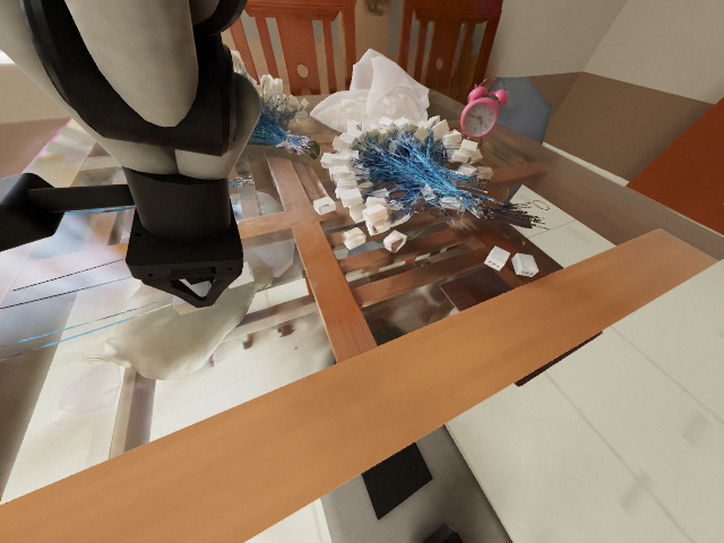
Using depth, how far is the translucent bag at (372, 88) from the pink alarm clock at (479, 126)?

Taking depth into account, the translucent bag at (372, 88) and the pink alarm clock at (479, 126) are 0.307 meters apart.

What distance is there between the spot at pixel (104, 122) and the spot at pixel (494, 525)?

The 3D distance between the spot at pixel (104, 122) and the spot at pixel (494, 525) comes to 1.090 meters.

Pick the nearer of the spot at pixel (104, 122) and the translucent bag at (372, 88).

Between the spot at pixel (104, 122) and the translucent bag at (372, 88), the one more in the foreground is the spot at pixel (104, 122).

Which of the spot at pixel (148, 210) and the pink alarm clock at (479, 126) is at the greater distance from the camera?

Comparing the spot at pixel (148, 210) with the pink alarm clock at (479, 126), the object at greater depth is the pink alarm clock at (479, 126).

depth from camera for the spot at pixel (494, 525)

The spot at pixel (494, 525) lies at roughly 0.637 meters from the camera.

